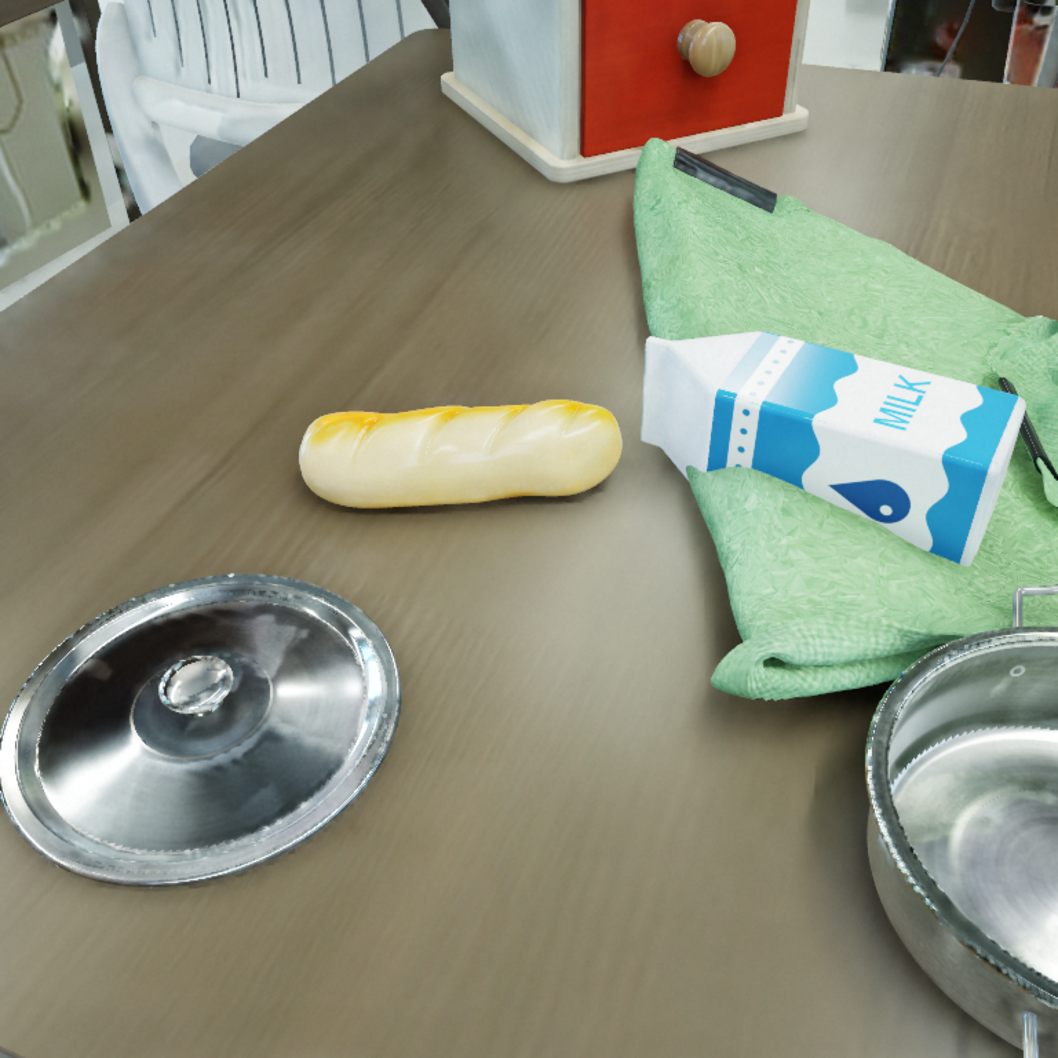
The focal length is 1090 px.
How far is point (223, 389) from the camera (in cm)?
39.2
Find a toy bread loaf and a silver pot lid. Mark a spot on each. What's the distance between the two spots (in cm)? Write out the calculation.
Toy bread loaf: pixel (374, 449), depth ≈ 32.8 cm
Silver pot lid: pixel (208, 718), depth ≈ 27.1 cm
Offset across the image ≈ 7.8 cm
Depth offset = 32.8 − 27.1 = 5.7 cm
Distance = √(offset across the image² + depth offset²) = √(7.8² + 5.7²) = 9.7 cm
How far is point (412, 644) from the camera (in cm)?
29.5
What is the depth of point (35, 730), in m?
0.274
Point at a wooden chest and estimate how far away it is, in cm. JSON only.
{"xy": [509, 54], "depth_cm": 53.5}
